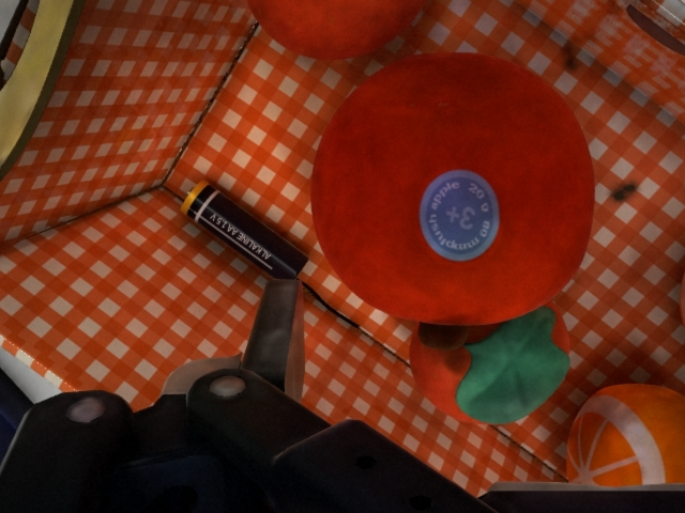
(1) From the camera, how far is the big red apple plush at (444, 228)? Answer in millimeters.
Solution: Its depth is about 215 millimetres.
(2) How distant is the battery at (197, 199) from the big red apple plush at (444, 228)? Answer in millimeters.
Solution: They're about 116 millimetres apart.
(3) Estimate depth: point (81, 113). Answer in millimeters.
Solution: Approximately 242 millimetres.
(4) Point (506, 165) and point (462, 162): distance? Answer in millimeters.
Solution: roughly 12 millimetres
